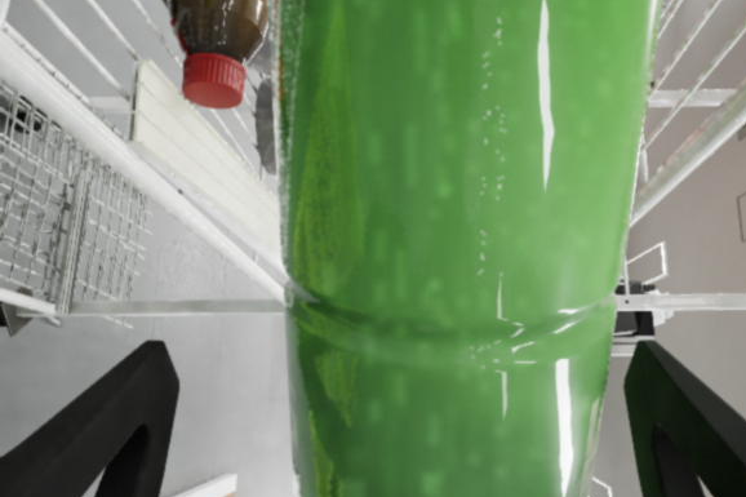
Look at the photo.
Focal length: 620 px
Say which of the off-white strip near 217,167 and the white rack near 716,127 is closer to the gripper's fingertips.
the white rack

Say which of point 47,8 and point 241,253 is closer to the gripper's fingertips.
point 47,8

